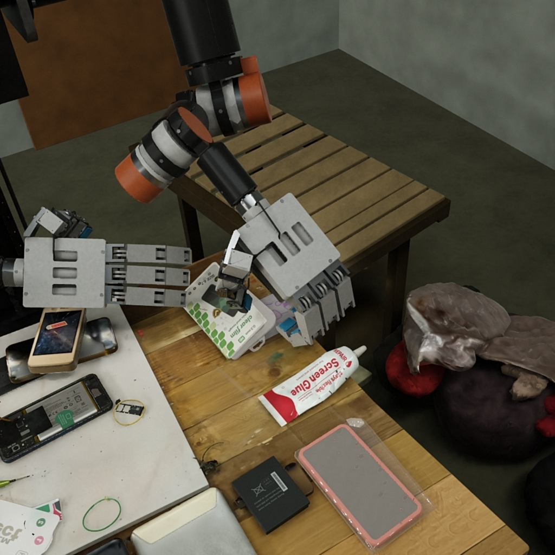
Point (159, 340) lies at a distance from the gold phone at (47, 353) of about 0.17 m.
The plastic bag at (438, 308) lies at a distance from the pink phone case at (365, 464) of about 0.82 m.
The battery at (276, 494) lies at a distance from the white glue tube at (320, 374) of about 0.19 m.
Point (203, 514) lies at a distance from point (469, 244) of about 1.74 m.
